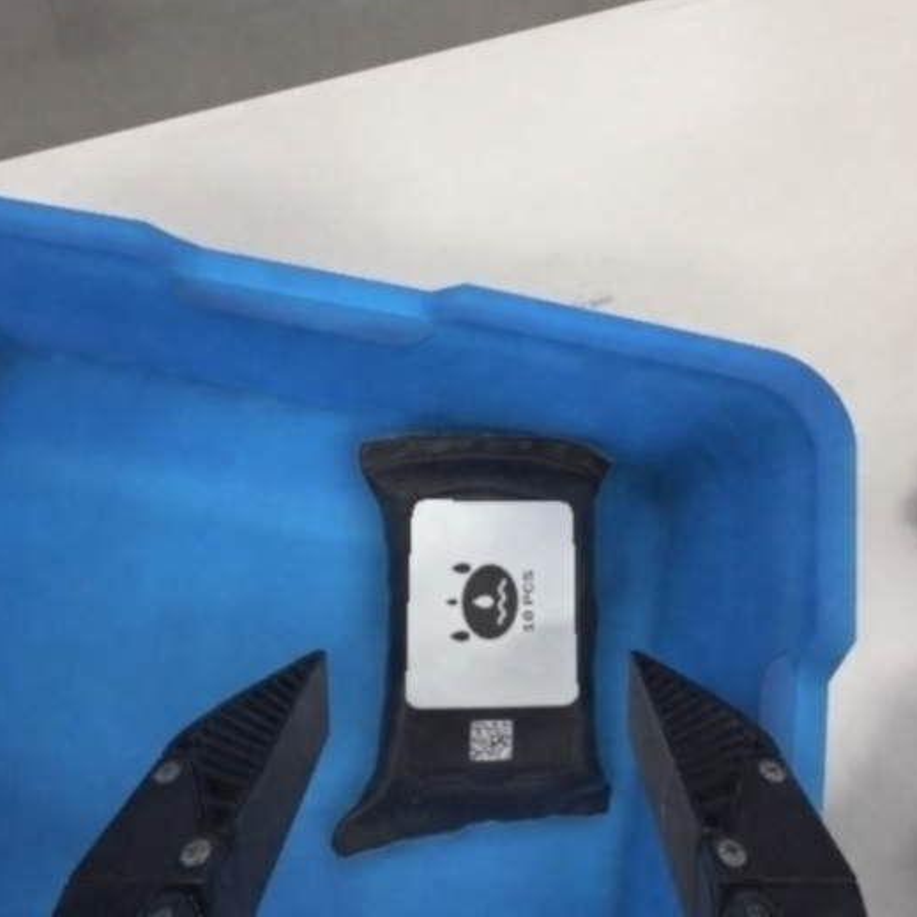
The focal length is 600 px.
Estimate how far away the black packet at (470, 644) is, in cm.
19.7
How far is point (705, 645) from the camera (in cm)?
19.0
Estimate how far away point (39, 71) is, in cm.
112.6
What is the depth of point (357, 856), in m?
0.201
